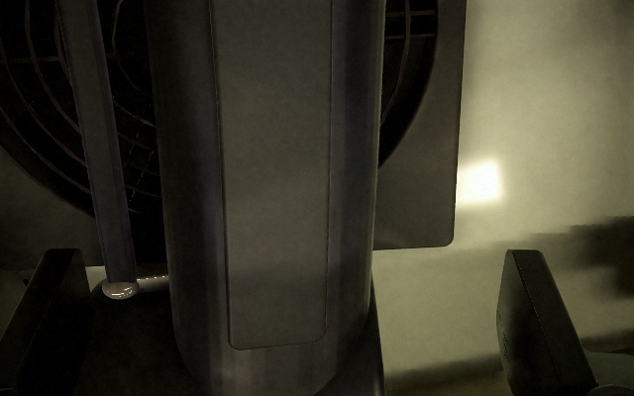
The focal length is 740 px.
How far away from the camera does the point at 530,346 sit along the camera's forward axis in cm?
13.2

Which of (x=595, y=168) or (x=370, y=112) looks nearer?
(x=370, y=112)

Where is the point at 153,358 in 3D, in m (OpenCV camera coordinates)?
(-0.038, 0.037, 0.172)

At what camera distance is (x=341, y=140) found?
13.8cm

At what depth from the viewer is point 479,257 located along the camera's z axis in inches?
8.58

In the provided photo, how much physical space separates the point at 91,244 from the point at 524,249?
0.377 ft

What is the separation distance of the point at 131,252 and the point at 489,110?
0.097 m

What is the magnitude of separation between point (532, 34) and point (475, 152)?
35 mm

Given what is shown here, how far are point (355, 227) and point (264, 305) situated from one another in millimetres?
25

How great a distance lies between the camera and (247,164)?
5.31 inches

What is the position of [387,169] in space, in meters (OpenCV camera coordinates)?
(0.018, -0.007, 0.187)

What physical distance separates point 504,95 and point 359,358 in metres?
0.077

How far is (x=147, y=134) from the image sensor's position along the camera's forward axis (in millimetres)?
186

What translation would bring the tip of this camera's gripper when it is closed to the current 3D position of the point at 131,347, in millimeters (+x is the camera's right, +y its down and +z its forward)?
(-39, 24, 8)

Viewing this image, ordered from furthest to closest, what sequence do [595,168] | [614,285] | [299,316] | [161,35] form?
[614,285] → [595,168] → [299,316] → [161,35]

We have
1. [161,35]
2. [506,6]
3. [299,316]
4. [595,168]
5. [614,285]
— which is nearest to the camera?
[161,35]

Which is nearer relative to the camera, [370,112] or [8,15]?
[370,112]

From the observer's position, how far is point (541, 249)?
217 mm

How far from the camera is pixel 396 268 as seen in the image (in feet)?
0.722

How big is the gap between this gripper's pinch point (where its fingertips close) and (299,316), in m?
0.018

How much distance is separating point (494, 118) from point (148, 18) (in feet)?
0.322

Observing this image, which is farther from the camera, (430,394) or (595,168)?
(430,394)

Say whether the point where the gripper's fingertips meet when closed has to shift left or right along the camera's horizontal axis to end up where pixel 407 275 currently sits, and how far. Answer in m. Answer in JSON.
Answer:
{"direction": "right", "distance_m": 0.032}

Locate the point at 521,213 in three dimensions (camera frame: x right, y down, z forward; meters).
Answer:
(0.058, 0.004, 0.210)

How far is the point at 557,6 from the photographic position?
0.582ft

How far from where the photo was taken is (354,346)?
0.170 m

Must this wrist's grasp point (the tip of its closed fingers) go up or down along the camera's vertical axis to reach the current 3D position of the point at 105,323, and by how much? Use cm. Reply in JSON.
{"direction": "down", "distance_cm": 1.9}
